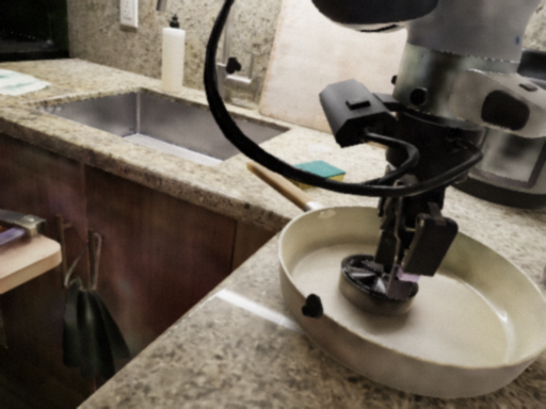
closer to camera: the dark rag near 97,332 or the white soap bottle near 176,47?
The dark rag
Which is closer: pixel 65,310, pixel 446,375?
Pixel 446,375
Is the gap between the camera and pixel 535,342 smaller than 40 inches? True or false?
True
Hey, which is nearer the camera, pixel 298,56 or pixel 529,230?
Pixel 529,230
